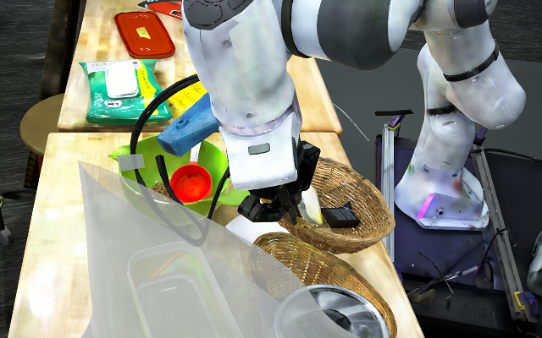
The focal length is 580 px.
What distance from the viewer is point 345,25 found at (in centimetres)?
50.8

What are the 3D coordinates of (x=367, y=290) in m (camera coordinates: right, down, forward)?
(0.143, 0.181, 0.865)

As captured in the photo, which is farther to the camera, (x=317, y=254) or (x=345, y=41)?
(x=317, y=254)

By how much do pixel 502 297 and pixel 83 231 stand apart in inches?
33.64

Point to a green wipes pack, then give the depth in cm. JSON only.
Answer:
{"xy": [120, 103], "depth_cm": 118.2}

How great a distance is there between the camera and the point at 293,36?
551 mm

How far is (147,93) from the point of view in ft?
3.967

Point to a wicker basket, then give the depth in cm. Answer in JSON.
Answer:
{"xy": [339, 242], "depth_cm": 74.7}

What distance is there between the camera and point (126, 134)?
46.17 inches

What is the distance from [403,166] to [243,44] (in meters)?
1.073

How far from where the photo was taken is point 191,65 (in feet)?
4.633

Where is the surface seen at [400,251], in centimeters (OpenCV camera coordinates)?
(28.3, 18.0, 126.2)

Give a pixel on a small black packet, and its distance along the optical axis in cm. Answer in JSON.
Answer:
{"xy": [338, 219], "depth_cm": 83.0}

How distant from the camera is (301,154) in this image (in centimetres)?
64.0

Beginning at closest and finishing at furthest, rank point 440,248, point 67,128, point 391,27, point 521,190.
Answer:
point 391,27
point 67,128
point 440,248
point 521,190

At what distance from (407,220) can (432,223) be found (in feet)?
0.192

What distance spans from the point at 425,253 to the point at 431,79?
0.376 meters

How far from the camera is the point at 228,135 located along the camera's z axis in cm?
57.8

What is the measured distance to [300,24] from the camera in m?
0.537

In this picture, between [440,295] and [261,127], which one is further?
[440,295]
